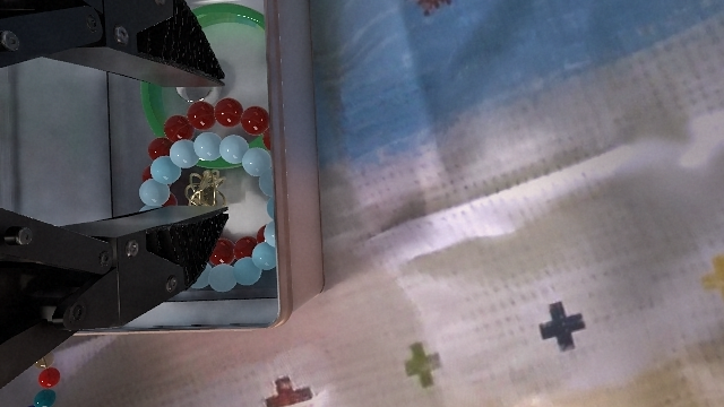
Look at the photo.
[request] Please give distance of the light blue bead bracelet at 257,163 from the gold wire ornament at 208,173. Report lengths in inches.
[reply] 1.3 inches
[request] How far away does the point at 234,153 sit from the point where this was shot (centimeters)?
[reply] 19.3 centimeters
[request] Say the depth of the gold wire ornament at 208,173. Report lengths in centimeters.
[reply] 21.1 centimeters
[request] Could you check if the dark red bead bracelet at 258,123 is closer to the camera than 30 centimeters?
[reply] Yep
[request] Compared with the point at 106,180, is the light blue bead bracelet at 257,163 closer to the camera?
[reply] Yep
